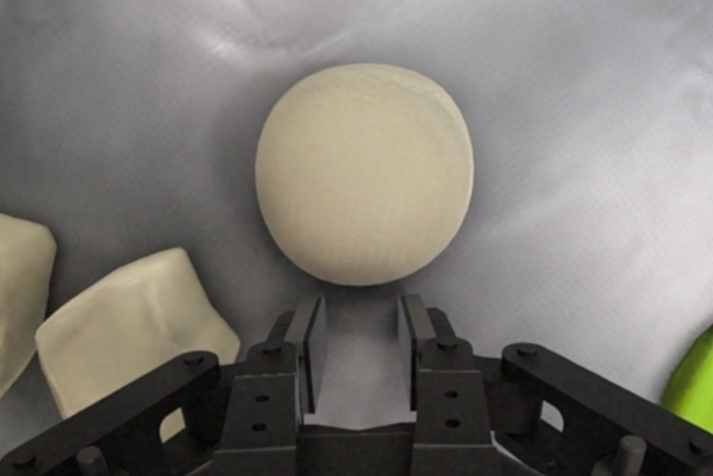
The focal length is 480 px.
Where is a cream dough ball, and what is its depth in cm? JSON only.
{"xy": [329, 193], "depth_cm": 11.2}
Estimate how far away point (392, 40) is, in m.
0.139
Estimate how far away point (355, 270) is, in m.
0.127
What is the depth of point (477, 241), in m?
0.157
